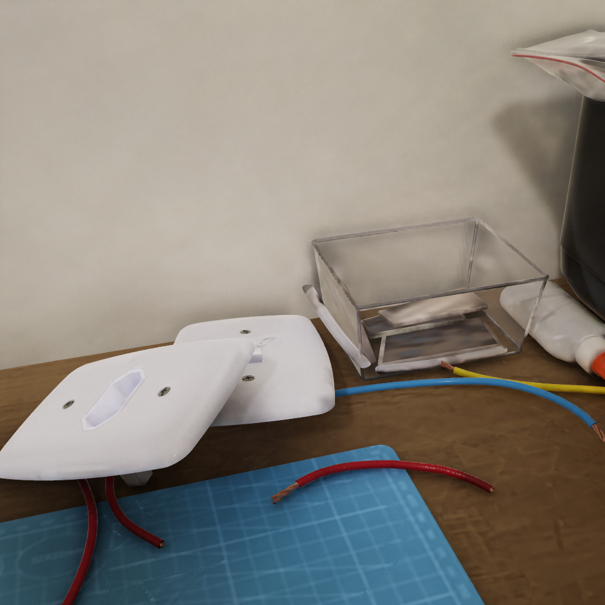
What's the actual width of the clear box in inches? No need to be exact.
about 5 in
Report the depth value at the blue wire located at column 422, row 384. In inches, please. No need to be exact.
about 16 in
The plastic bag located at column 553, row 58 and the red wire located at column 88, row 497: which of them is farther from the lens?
the plastic bag
